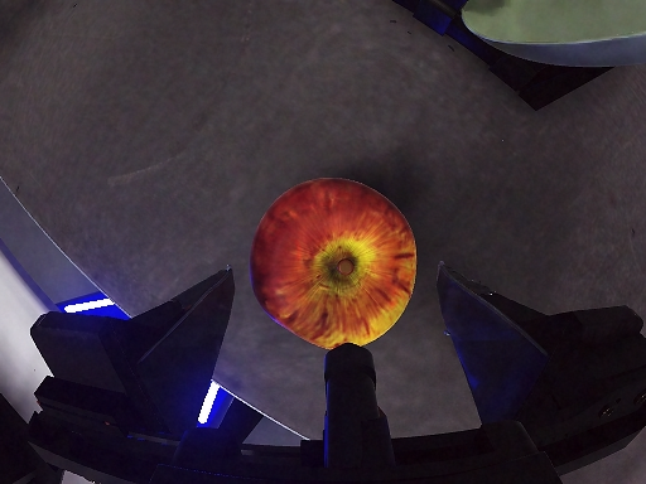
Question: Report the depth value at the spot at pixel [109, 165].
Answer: ~176 mm

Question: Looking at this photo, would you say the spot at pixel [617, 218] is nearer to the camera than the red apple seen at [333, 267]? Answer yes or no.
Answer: no

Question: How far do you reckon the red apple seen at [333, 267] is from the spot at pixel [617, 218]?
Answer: ~216 mm

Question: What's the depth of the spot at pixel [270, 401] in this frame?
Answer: ~180 mm

